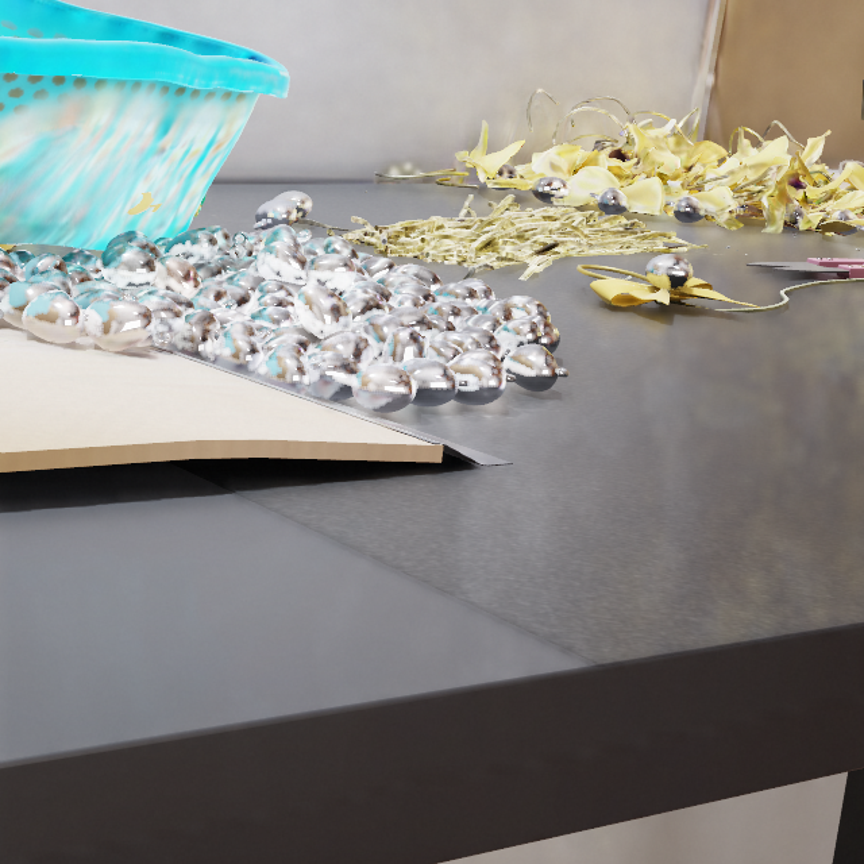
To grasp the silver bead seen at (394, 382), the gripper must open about 16 millimeters.
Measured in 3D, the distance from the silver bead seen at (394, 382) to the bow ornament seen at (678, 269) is 234 millimeters.
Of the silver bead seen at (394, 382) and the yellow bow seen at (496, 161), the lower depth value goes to the silver bead.
